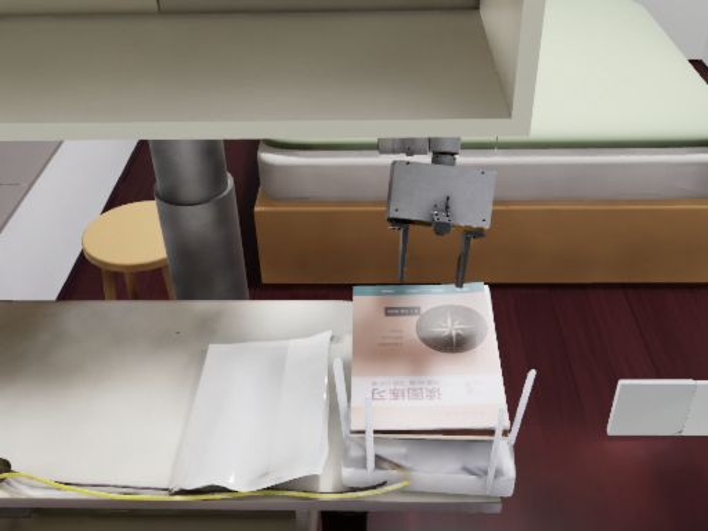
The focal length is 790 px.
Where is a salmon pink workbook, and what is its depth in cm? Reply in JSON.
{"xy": [427, 332], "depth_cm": 118.9}
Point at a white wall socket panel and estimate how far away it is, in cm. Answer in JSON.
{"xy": [668, 398], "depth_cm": 92.6}
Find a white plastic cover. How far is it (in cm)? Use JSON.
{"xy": [242, 397], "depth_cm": 121.0}
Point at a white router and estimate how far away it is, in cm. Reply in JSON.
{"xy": [396, 466], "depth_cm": 106.4}
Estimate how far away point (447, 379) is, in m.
1.11
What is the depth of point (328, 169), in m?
2.43
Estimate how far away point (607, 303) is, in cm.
255.6
